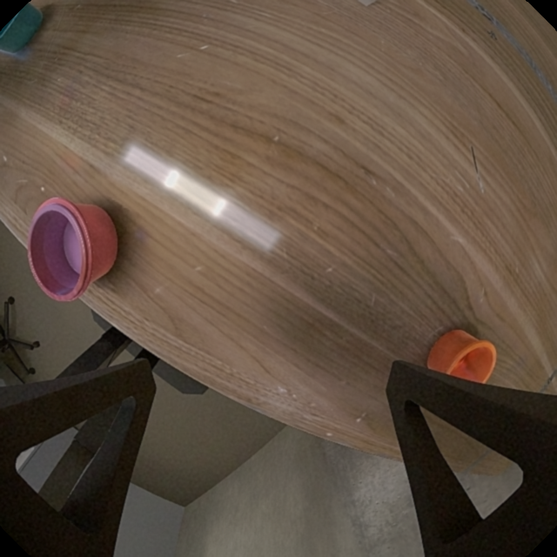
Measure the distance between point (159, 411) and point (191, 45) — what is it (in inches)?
65.39

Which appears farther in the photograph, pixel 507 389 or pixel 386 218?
pixel 386 218

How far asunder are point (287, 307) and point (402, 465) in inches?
30.39

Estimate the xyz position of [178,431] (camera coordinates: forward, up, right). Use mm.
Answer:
(1345, -969, -632)

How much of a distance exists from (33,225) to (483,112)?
1.153ft

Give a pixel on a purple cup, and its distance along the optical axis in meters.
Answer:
[52,223], 0.131 meters

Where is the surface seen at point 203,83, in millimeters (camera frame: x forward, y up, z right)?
(134, 133, -51)

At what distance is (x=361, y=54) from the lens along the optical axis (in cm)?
12.7

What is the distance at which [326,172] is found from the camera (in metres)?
0.15

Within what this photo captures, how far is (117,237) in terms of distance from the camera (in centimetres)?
16.2

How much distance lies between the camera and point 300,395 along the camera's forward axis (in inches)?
7.85

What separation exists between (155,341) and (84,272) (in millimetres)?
84

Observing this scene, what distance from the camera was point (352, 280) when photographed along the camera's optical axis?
0.17 meters

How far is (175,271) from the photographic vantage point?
17.0cm

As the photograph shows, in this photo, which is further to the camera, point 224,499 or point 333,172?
point 224,499

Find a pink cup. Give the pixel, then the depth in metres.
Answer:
(101, 232), 0.138 metres

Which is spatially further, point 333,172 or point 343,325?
point 343,325

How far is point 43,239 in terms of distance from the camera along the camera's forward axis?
129 mm

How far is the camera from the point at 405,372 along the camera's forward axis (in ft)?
0.23
